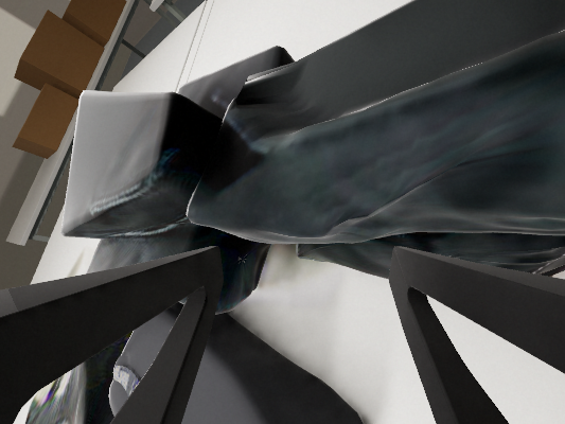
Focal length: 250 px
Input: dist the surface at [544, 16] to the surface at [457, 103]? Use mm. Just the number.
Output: 69
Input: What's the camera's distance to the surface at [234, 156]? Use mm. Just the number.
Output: 165
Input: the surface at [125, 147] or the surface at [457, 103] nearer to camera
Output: surface at [457, 103]
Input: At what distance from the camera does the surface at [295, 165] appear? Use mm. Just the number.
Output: 129
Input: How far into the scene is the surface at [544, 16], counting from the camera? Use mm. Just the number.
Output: 98
